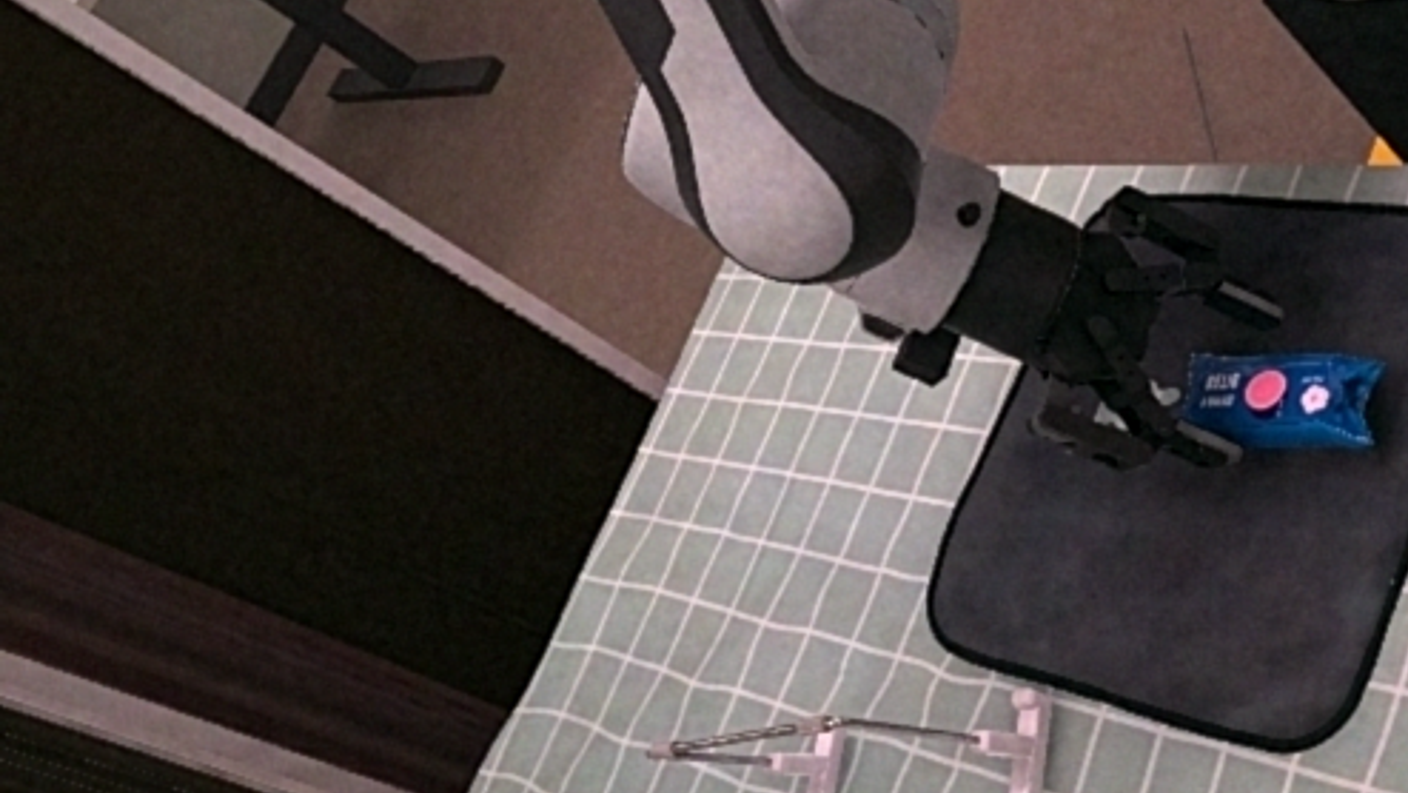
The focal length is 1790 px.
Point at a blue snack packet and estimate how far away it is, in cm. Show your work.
Location: (1309, 409)
Edges: (1284, 356), (1284, 447)
Size in the image = 447 - 356 = 91 px
Physical size ≈ 4.5 cm
Depth = focal length * physical size / size in the image = 1790 * 4.5 / 91 = 88.5 cm
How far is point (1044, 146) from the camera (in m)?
2.347
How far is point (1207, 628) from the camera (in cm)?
89.0
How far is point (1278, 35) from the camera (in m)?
2.175
